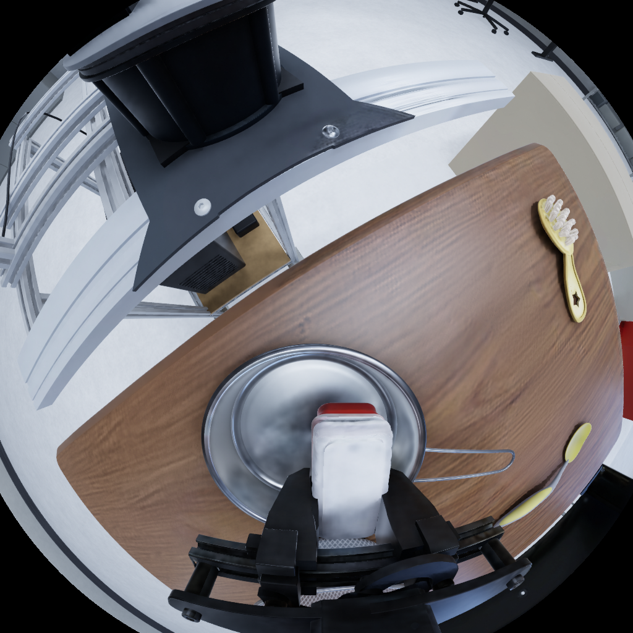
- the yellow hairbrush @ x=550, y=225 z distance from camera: 11.7 cm
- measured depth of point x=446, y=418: 12.7 cm
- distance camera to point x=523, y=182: 12.7 cm
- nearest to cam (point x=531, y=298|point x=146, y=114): point x=146, y=114
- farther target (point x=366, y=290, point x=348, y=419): point x=366, y=290
